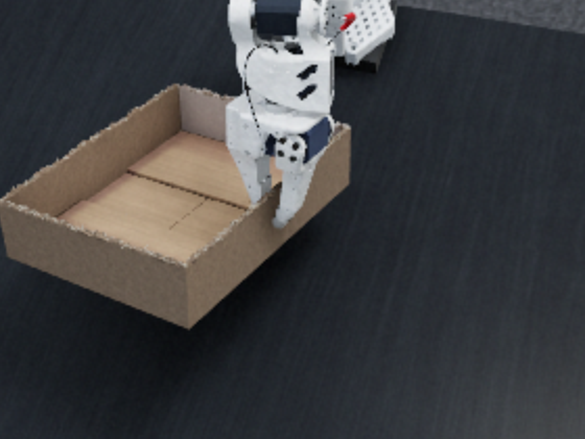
Out of the spot at pixel (379, 402) and the spot at pixel (469, 40), the one further from the camera is the spot at pixel (469, 40).
The distance from the camera to the spot at pixel (291, 306) is 966 millimeters.
From the viewpoint of this photo, the spot at pixel (19, 176) is 1054 millimeters away.
The camera is separated from the spot at pixel (308, 279) by 979 millimeters.
Going straight from the spot at pixel (469, 40) to the spot at pixel (379, 402) covers 369 millimeters.
The straight-line distance between the spot at pixel (19, 176) and the spot at pixel (291, 306) is 280 millimeters.
distance from the spot at pixel (420, 95) to the spot at pixel (308, 279) is roughly 212 millimeters
